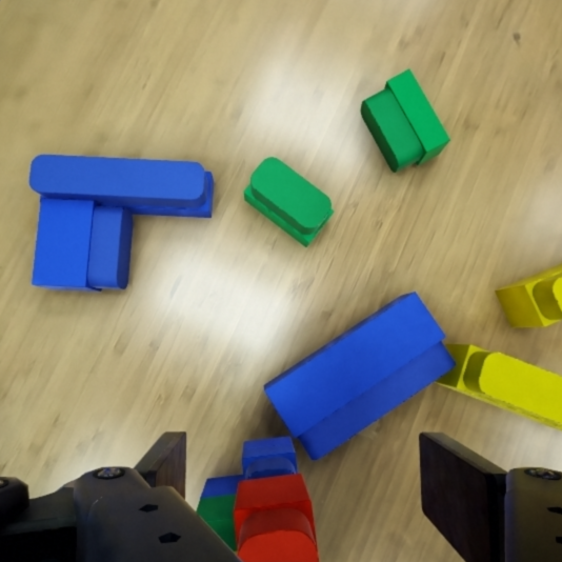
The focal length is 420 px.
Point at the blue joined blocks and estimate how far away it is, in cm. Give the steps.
Location: (46, 178)
Edge pixels: (29, 181), (213, 190)
Size in the image = √((213 − 29)² + (190 − 181)²) = 184 px
Physical size ≈ 12.9 cm
Distance from the camera = focal length × physical size ÷ size in the image = 420 × 12.9 ÷ 184 = 29.4 cm
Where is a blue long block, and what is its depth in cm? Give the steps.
Location: (385, 364)
Edge pixels: (286, 425), (437, 324)
Size in the image = √((437 − 286)² + (425 − 324)²) = 182 px
Physical size ≈ 12.6 cm
Distance from the camera = focal length × physical size ÷ size in the image = 420 × 12.6 ÷ 182 = 29.1 cm
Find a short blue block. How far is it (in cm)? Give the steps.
Location: (67, 241)
Edge pixels: (79, 290), (86, 200)
Size in the image = √((86 − 79)² + (290 − 200)²) = 90 px
Physical size ≈ 6.5 cm
Distance from the camera = focal length × physical size ÷ size in the image = 420 × 6.5 ÷ 90 = 30.3 cm
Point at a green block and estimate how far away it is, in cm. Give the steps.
Location: (299, 207)
Edge pixels: (252, 172), (323, 226)
Size in the image = √((323 − 252)² + (226 − 172)²) = 89 px
Physical size ≈ 6.5 cm
Distance from the camera = focal length × physical size ÷ size in the image = 420 × 6.5 ÷ 89 = 30.7 cm
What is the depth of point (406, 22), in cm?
35.8
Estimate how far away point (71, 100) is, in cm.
34.6
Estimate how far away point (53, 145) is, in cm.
34.1
